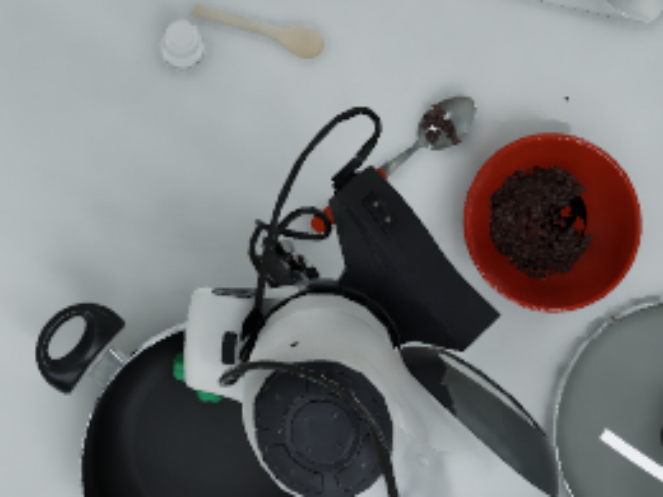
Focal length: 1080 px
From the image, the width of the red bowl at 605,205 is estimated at 0.159 metres.
